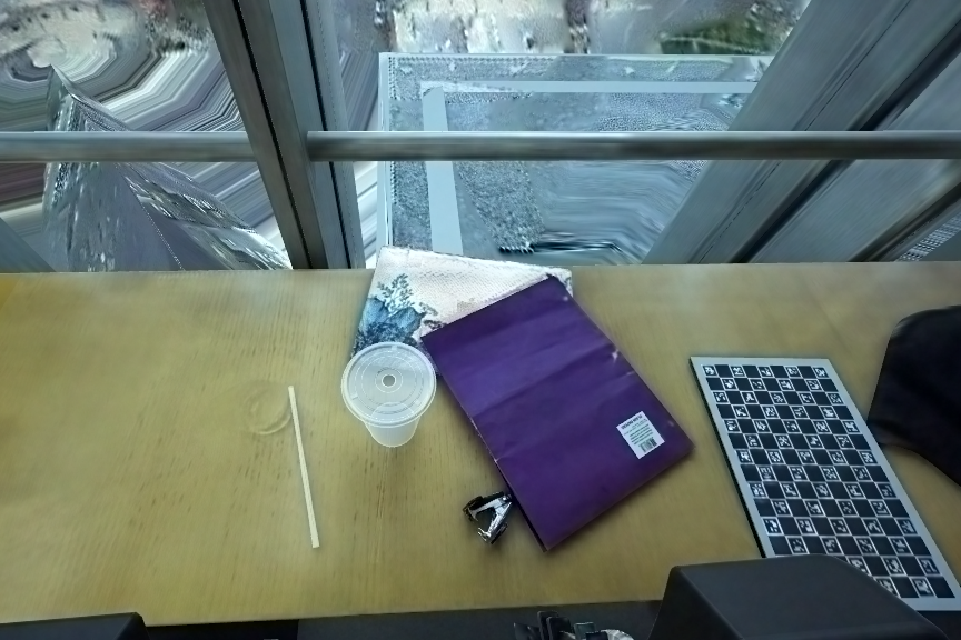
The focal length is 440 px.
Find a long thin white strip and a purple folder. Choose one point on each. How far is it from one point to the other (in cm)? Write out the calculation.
Long thin white strip: pixel (296, 420), depth ≈ 55.2 cm
Purple folder: pixel (536, 406), depth ≈ 55.5 cm
Difference across the image ≈ 30.1 cm
Depth difference = 55.5 - 55.2 = 0.3 cm
Total distance = √(difference across the image² + depth difference²) = √(30.1² + 0.3²) = 30.1 cm
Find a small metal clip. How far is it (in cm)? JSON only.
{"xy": [476, 505], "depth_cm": 48.7}
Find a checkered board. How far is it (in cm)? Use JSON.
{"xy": [828, 490], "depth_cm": 52.1}
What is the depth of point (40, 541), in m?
0.476
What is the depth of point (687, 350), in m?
0.633
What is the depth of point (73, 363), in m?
0.595
